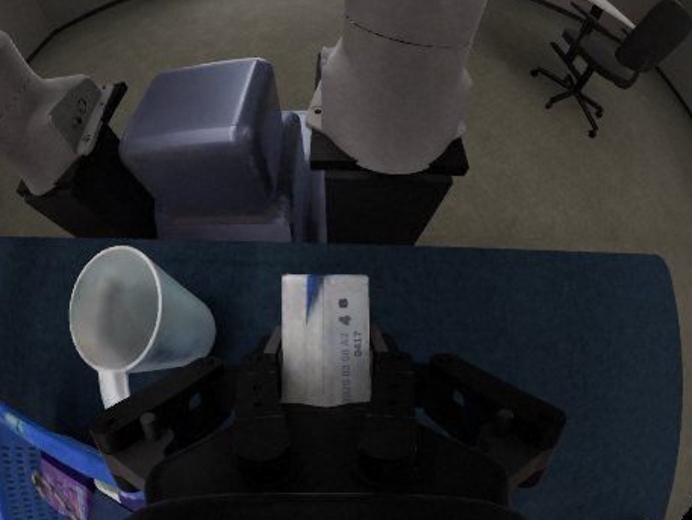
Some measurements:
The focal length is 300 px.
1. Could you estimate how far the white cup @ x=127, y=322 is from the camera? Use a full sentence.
The depth of the white cup @ x=127, y=322 is 7.7 inches.
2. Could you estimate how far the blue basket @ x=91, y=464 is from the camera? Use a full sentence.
The depth of the blue basket @ x=91, y=464 is 4.3 inches.
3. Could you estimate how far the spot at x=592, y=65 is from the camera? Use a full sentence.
The depth of the spot at x=592, y=65 is 40.4 inches.
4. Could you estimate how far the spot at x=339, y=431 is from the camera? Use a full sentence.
The depth of the spot at x=339, y=431 is 2.7 inches.
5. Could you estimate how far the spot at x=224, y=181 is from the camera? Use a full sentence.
The depth of the spot at x=224, y=181 is 14.5 inches.
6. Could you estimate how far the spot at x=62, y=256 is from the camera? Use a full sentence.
The depth of the spot at x=62, y=256 is 10.1 inches.
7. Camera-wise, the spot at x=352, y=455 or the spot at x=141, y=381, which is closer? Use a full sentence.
Between the spot at x=352, y=455 and the spot at x=141, y=381, the one more in the foreground is the spot at x=352, y=455.
